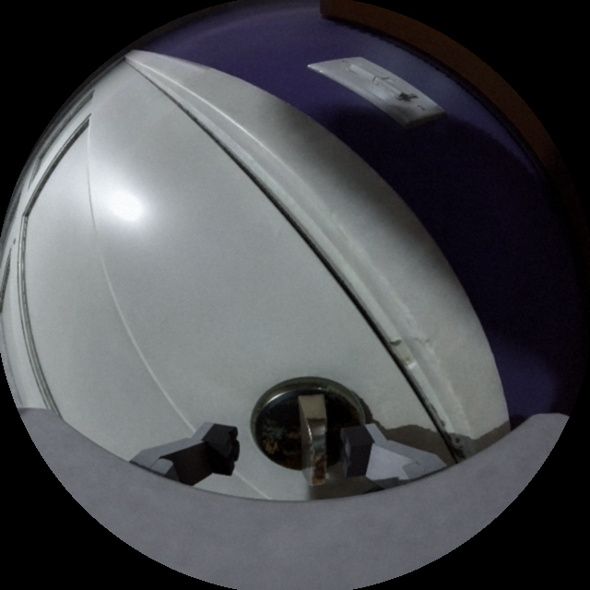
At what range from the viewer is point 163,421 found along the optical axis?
11.6cm

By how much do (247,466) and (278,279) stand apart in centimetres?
11.8

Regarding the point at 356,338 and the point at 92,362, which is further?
the point at 92,362

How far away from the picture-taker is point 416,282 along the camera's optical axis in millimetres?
83

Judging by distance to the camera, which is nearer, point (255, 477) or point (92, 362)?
point (255, 477)

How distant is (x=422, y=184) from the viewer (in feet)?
0.345

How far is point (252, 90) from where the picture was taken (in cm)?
9.4

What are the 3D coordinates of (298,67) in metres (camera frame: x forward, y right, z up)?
(0.118, 0.003, 0.229)

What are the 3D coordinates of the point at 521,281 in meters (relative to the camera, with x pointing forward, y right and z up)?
(0.098, 0.190, 0.011)

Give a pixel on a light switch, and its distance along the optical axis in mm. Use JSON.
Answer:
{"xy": [406, 113], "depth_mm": 103}

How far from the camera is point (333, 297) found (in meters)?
0.102

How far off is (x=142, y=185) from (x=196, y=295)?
10.3 centimetres

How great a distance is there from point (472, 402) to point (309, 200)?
145mm

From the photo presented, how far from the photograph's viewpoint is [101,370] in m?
0.120

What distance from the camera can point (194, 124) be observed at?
11.3 centimetres

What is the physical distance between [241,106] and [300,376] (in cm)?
17.0

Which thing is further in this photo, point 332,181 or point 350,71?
point 350,71

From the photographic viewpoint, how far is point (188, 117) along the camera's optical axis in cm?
11.4
